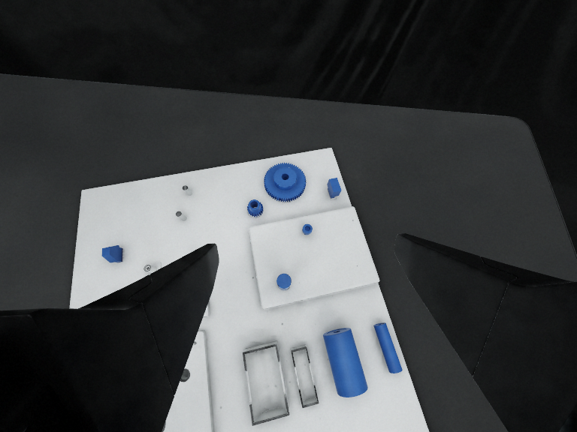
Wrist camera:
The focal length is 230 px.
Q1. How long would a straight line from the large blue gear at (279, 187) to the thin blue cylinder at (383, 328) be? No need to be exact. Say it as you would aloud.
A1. twenty-two centimetres

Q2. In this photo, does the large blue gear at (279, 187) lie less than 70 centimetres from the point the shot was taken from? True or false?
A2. true

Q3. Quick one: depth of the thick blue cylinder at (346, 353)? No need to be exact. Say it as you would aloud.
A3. twenty-four centimetres

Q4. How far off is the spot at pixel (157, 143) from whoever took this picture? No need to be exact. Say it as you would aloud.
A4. thirty-eight centimetres

